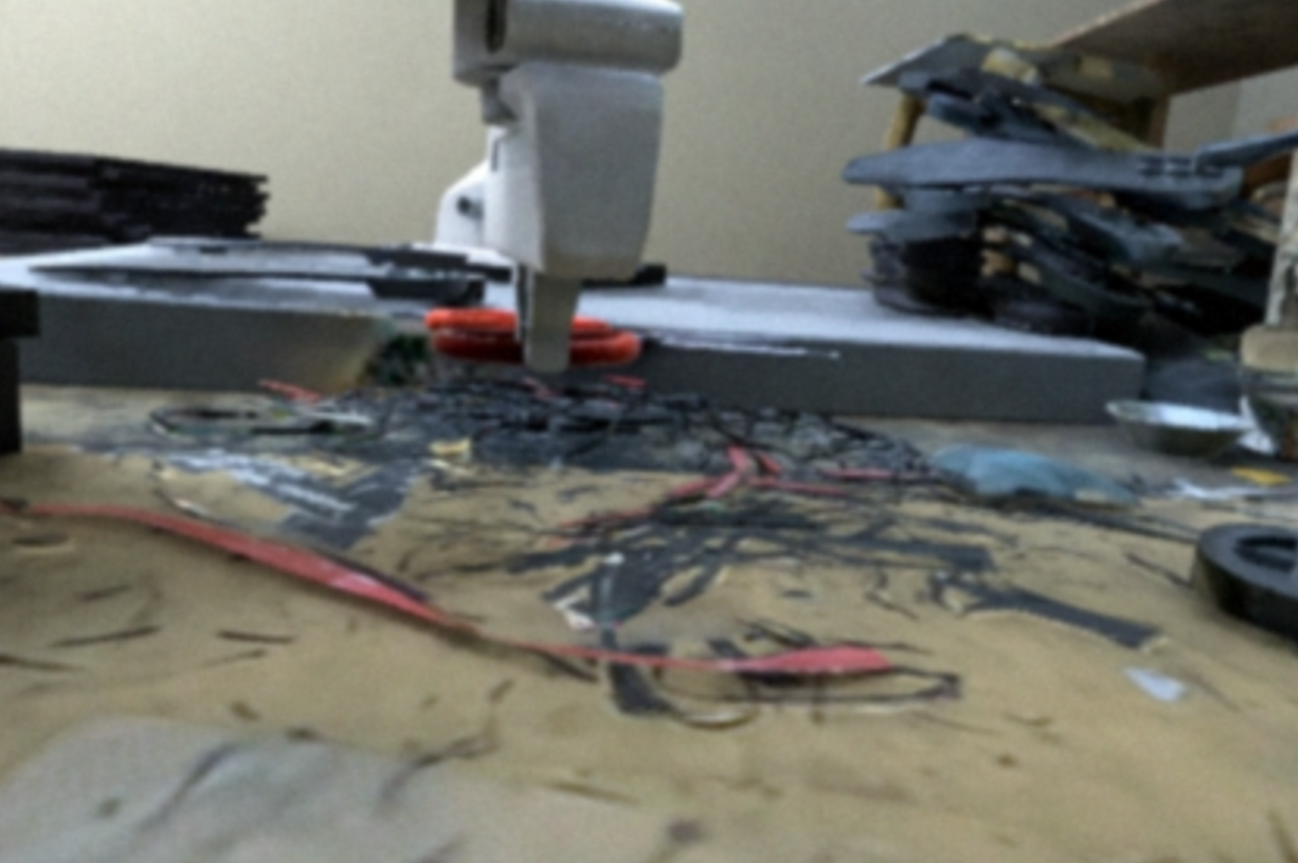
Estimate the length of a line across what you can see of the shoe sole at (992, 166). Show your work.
Real span: about 29.6 cm
Edges: (857, 157), (1238, 185)
Span in the image = sqrt((1238 - 857)^2 + (185 - 157)^2) = 382 px
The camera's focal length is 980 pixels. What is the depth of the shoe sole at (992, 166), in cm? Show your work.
Distance = focal length * real span / span in the image = 980 * 29.6 / 382 = 75.9 cm
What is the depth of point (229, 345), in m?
0.596
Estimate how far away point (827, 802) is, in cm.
20.4
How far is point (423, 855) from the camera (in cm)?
17.8
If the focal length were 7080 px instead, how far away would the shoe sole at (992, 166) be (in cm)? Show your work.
Distance = focal length * real span / span in the image = 7080 * 29.6 / 382 = 548.6 cm
